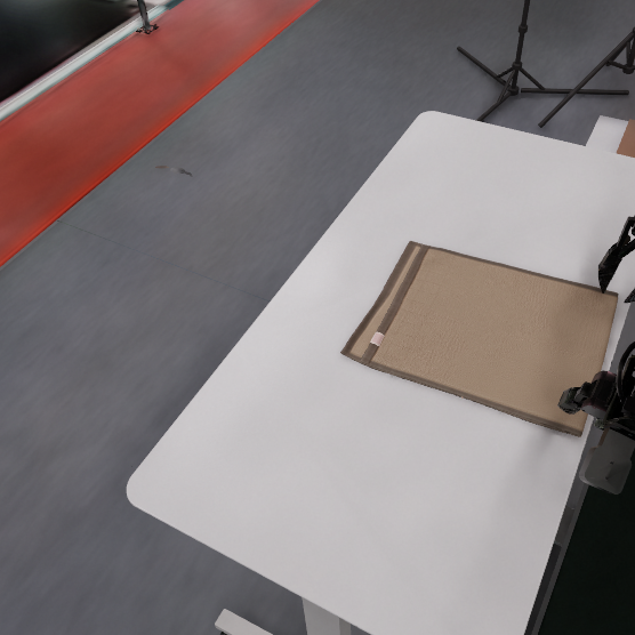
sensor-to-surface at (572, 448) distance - 1.07 m.
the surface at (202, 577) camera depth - 1.77 m.
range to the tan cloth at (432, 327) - 1.24 m.
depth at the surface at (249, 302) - 2.42 m.
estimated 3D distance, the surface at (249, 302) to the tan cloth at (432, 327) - 1.27 m.
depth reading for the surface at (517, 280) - 1.31 m.
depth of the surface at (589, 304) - 1.26 m.
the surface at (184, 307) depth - 2.42 m.
